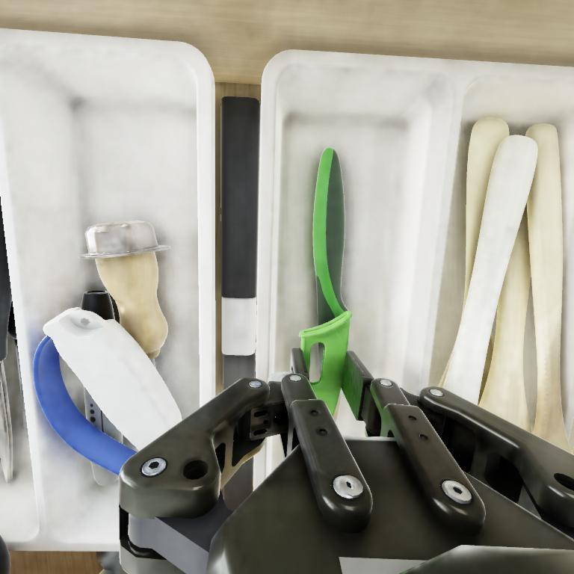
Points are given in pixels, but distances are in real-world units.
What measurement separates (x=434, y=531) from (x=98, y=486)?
23.8 cm

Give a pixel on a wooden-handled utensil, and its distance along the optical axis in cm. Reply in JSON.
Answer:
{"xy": [137, 266], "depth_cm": 15.7}

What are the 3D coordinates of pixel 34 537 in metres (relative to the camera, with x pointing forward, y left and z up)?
(0.168, 0.152, -0.151)

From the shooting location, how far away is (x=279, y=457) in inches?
8.39

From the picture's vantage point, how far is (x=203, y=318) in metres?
0.150

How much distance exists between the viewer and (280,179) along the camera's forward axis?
0.177 meters

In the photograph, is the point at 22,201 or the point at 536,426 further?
the point at 536,426

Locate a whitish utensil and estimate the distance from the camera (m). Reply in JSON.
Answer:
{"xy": [509, 184], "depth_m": 0.161}

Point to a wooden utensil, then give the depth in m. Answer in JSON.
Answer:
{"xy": [548, 301], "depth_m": 0.164}

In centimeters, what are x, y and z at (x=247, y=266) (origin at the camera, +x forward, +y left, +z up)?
(17.4, 2.4, 1.3)

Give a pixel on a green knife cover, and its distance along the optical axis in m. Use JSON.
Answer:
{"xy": [339, 335], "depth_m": 0.158}

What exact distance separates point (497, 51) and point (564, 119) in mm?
72

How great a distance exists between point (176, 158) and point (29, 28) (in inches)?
3.14

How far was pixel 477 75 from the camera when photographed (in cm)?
13.5

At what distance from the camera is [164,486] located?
0.209 ft

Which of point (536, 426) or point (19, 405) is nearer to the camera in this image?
point (536, 426)

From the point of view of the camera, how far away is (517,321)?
17.4 centimetres

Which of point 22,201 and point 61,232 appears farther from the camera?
point 61,232

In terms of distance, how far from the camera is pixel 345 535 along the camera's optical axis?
58 mm

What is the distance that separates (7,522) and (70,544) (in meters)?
0.048

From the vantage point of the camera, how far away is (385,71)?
0.442 ft
